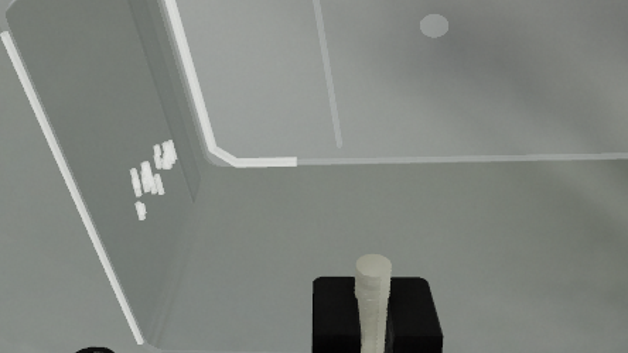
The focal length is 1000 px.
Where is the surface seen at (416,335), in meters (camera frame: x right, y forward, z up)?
(0.016, 0.155, -0.025)

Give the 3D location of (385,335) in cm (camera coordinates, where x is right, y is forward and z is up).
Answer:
(1.2, 16.8, -2.7)

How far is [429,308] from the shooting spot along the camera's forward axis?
6.34 inches

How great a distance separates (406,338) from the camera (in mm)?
155

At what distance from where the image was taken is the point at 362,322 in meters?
0.166

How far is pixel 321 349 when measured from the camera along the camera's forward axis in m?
0.156

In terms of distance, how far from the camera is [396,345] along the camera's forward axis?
0.155m

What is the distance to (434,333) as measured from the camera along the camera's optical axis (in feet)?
0.508

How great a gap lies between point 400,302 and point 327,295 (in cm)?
1.2

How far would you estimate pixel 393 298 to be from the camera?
0.163 metres

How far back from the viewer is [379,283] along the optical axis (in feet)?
0.526

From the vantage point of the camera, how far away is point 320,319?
15.8 cm

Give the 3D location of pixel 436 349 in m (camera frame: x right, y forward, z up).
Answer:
(0.019, 0.156, -0.027)
